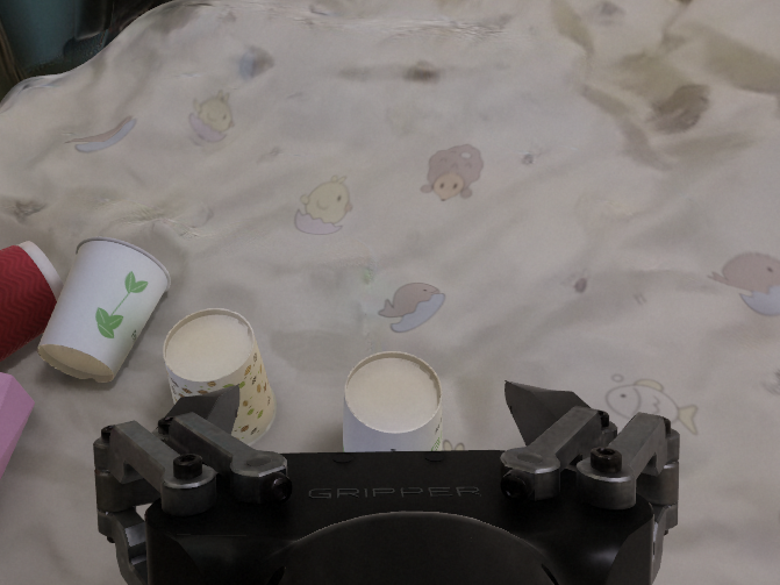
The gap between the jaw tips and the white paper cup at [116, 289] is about 24.9 centimetres.
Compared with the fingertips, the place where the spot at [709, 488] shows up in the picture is lower.
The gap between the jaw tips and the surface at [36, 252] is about 31.2 centimetres.
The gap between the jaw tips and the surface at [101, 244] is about 27.3 centimetres.
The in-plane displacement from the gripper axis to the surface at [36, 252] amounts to 22.8 centimetres left and 3.0 centimetres up.
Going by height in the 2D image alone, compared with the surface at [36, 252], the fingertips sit lower.
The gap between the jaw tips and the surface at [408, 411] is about 10.4 centimetres.
